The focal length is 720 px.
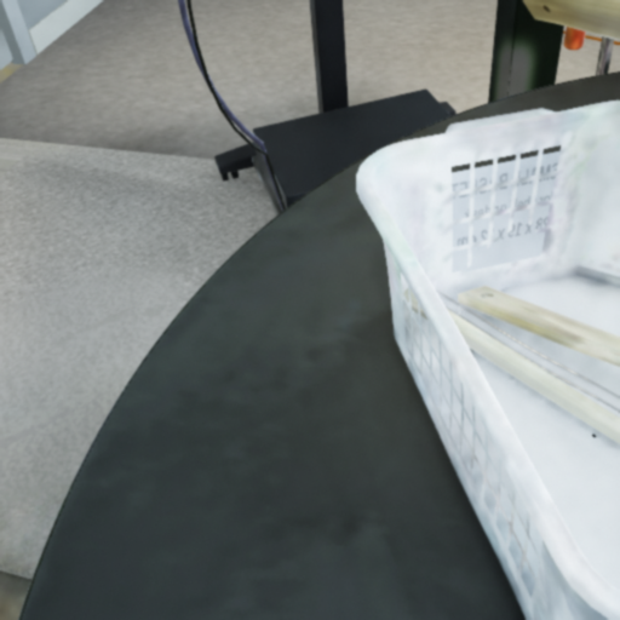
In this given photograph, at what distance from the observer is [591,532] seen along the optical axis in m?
0.360

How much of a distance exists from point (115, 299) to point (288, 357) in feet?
4.183

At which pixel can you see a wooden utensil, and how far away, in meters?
(567, 329), 0.397 meters

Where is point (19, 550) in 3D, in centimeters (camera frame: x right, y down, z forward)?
(-49.0, 40.6, 122.4)

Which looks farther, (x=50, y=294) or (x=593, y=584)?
(x=50, y=294)

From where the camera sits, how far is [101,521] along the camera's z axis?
390 mm

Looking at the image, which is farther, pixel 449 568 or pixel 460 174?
pixel 460 174

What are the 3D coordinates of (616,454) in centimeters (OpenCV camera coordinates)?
(16.5, 7.8, 39.0)

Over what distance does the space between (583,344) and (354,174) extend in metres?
0.282

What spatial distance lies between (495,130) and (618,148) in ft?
0.272

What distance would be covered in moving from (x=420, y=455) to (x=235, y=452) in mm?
105

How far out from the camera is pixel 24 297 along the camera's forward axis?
1.695 m

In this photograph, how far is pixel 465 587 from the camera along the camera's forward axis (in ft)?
1.139

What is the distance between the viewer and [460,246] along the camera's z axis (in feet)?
1.519

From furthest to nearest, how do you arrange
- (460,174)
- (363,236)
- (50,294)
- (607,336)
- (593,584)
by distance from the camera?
(50,294) > (363,236) > (460,174) > (607,336) > (593,584)

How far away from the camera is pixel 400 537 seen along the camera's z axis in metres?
0.369

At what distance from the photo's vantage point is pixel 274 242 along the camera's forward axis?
0.550 m

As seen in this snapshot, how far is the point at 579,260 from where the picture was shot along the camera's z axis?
48.8cm
